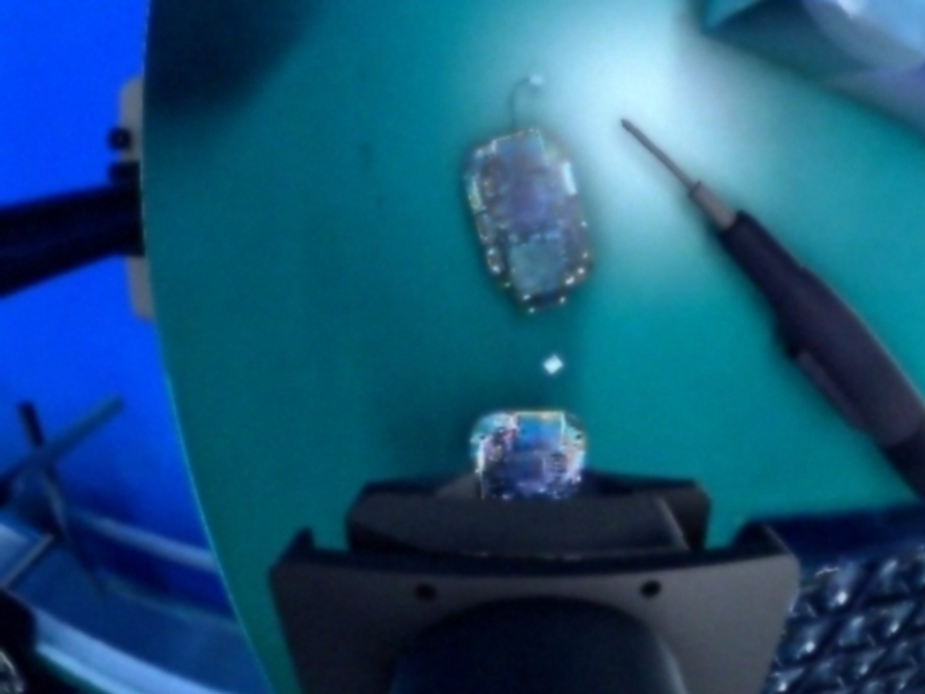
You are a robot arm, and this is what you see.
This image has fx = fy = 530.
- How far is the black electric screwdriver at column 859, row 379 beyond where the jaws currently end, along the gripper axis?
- Around 0.8 cm.
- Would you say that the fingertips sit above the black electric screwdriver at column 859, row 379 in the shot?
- No.
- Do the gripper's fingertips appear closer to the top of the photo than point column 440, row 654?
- Yes.
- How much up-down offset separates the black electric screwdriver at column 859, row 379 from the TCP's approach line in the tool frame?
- Up 3.3 cm.
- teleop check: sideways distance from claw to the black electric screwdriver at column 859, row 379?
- Right 14.3 cm.
